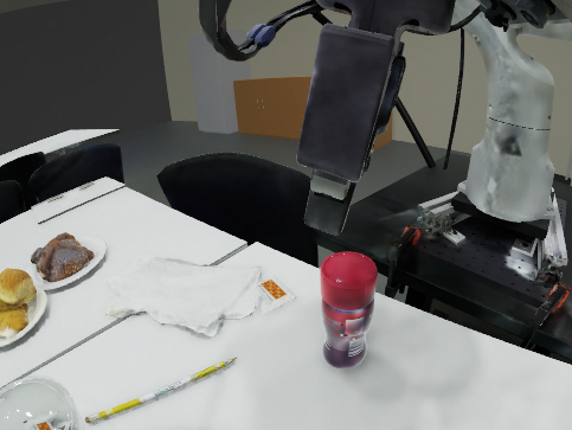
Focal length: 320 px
1. How far away does the spot at pixel [435, 26] sit from the point where this was shot? Use mm. Return JSON.
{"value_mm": 121}
2. How far is the golden bread roll at pixel [0, 294] from me, looking through this camera? Use mm. Return JSON.
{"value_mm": 328}
3. By how much does the camera's distance to the white napkin at pixel [195, 300] exceed its distance to the red purple bottle at pixel [340, 323]? Use mm. Return JSON.
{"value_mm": 144}
4. Distance from camera to the spot at pixel [152, 384]: does it exceed 600 millimeters? Return JSON.
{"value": false}
5. camera to the spot at pixel [245, 402] distance pls
Use mm. Return JSON.
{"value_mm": 273}
6. Give an estimate of the distance between the spot at pixel [152, 384] and the white napkin at pixel [195, 300]. Use mm. Return JSON.
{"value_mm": 141}
